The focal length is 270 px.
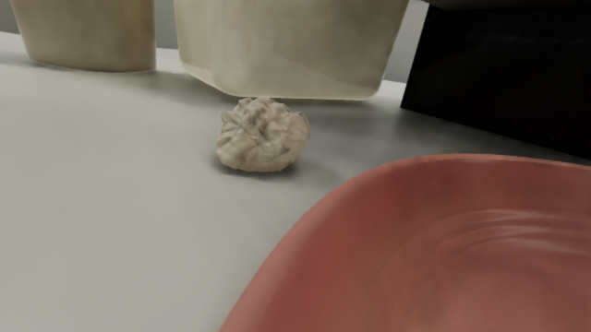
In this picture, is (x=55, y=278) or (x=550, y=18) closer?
(x=55, y=278)

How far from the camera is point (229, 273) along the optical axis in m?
0.065

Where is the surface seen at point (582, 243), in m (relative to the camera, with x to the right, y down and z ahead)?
(0.089, 0.024, 0.084)

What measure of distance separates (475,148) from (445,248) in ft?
0.599

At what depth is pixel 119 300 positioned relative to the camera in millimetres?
55

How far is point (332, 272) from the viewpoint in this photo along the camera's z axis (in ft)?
0.131

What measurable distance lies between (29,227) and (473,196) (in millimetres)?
124

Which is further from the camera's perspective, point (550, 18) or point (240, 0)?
point (550, 18)

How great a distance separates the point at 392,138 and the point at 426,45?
19.0 cm

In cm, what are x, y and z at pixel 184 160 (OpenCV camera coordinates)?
(-5.0, -0.2, 12.0)

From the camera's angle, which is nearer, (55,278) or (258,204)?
(55,278)

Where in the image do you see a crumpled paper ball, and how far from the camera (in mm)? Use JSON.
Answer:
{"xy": [259, 148], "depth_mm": 114}

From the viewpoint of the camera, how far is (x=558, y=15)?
0.758ft

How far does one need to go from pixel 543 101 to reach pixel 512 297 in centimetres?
26.7

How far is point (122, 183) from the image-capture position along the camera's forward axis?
0.096 meters

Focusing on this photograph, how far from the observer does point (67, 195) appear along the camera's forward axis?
8.5 cm

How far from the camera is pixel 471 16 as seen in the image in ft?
0.929

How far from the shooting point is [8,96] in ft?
0.571
